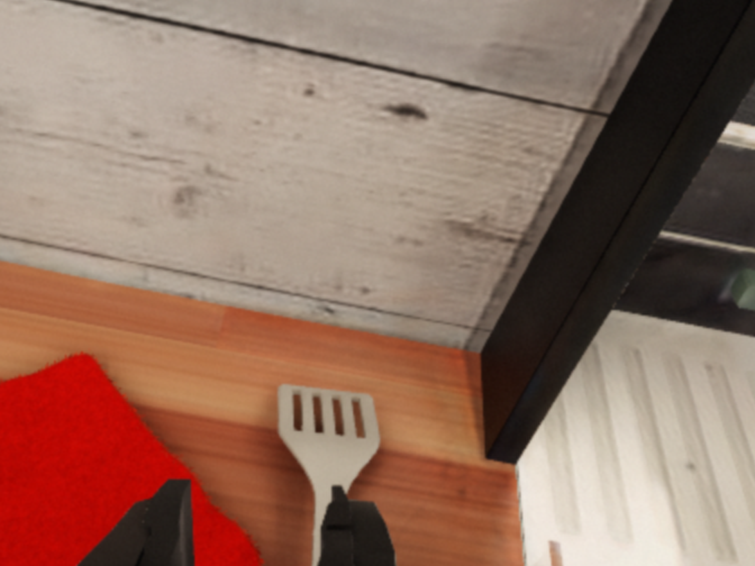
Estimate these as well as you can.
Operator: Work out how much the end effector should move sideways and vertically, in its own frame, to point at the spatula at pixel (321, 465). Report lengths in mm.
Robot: right by 13 and down by 27
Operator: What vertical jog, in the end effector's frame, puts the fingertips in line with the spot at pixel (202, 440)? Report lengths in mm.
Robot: down by 28
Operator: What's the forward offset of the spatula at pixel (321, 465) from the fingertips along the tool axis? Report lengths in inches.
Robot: 2.5
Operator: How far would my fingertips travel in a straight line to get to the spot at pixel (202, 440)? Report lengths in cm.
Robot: 9.0
